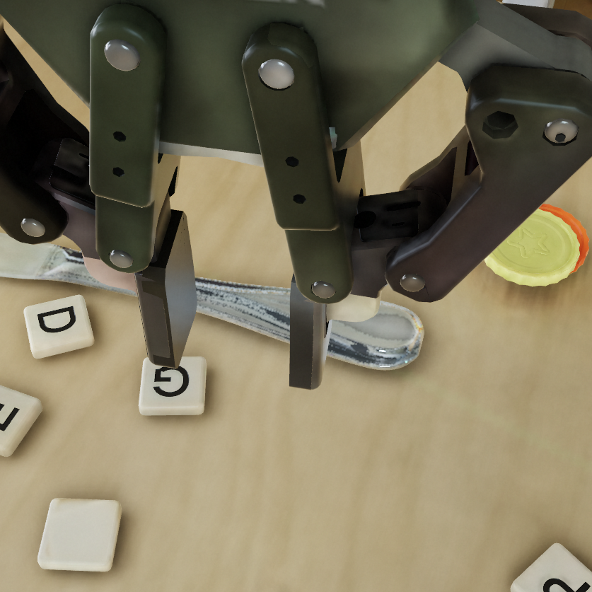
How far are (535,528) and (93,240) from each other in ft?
0.468

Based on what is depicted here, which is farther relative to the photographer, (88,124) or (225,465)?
(88,124)

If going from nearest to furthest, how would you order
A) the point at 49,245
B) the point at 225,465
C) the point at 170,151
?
1. the point at 170,151
2. the point at 225,465
3. the point at 49,245

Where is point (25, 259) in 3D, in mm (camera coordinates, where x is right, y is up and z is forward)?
(-89, 12, 316)

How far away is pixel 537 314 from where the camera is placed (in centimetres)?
30.8

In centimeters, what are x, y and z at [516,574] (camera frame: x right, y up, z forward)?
(5.8, -7.4, 25.0)

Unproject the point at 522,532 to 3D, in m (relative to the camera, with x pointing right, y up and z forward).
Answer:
(0.062, -0.064, 0.258)

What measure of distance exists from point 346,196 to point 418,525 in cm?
11.3

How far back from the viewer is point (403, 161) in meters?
0.356

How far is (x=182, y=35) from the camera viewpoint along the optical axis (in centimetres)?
15.7

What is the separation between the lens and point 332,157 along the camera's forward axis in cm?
16.9

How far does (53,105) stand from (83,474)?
0.111m

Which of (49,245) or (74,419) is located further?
(49,245)

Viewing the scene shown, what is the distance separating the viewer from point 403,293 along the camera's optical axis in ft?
0.635

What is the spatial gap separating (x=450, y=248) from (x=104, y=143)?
0.220 ft

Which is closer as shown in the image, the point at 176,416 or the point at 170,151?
the point at 170,151

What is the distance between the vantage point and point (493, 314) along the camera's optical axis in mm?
308

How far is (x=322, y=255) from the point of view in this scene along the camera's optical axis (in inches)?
7.45

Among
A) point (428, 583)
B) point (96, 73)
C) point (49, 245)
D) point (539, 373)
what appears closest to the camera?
point (96, 73)

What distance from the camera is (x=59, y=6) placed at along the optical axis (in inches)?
6.21

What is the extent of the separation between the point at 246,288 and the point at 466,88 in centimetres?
15.3

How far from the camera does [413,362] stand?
0.968ft

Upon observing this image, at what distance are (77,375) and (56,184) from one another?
105mm
